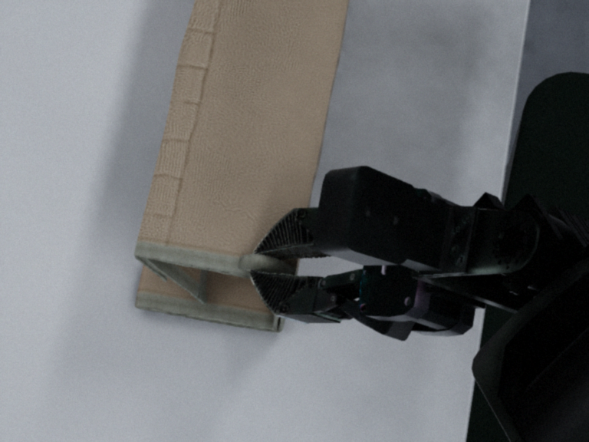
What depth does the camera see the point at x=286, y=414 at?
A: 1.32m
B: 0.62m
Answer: A
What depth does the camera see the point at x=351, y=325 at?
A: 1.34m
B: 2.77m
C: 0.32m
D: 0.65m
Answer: A
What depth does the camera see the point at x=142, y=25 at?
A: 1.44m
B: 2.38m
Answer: A
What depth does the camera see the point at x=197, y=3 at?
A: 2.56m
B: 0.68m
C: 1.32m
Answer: C
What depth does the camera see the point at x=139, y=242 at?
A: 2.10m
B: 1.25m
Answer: B
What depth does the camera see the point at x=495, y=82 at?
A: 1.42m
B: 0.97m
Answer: A
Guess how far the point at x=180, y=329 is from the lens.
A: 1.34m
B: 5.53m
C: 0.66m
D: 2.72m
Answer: A
